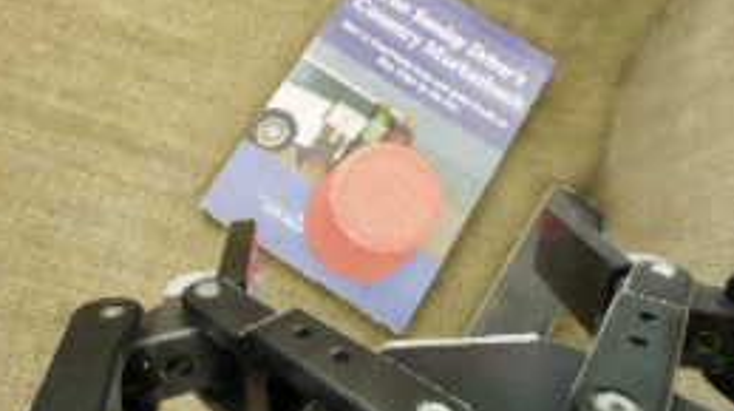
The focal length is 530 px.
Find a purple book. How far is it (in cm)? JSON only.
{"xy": [375, 58], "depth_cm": 36.9}
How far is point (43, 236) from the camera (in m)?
0.327
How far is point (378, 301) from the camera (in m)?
0.339
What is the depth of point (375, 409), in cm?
7.4
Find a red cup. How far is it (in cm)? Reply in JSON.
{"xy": [369, 182], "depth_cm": 26.6}
